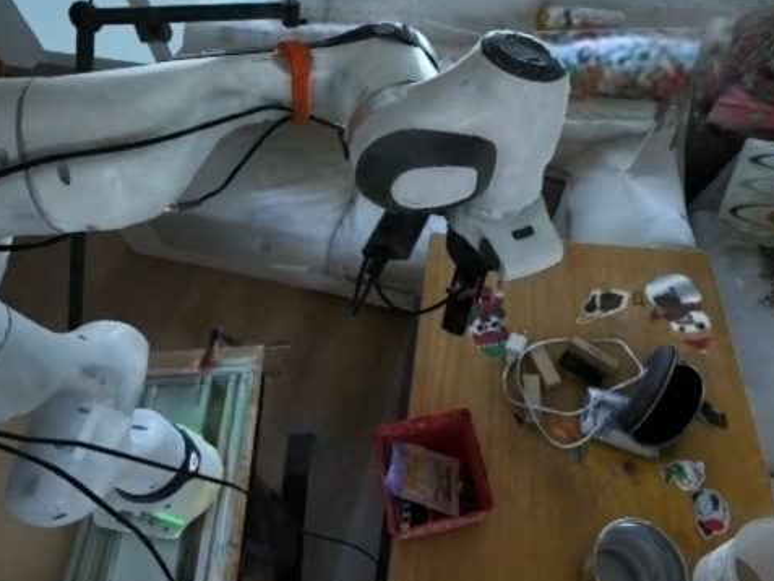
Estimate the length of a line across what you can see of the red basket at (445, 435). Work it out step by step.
Real size ≈ 13.3 cm
Edge pixels: (381, 484), (483, 460)
Size in the image = sqrt((483 - 381)^2 + (484 - 460)^2) = 105 px
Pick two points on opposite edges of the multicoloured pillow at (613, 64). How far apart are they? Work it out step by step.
Real size ≈ 22.2 cm
Edge pixels: (613, 29), (613, 98)
Size in the image = 98 - 29 = 69 px
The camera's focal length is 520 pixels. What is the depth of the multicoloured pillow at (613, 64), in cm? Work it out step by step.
Depth = focal length * real size / size in the image = 520 * 22.2 / 69 = 167.3 cm
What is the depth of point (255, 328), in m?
1.956
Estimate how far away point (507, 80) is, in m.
0.370
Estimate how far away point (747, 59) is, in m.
1.764
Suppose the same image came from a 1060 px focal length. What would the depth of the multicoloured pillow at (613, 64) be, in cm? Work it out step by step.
Depth = focal length * real size / size in the image = 1060 * 22.2 / 69 = 341.0 cm
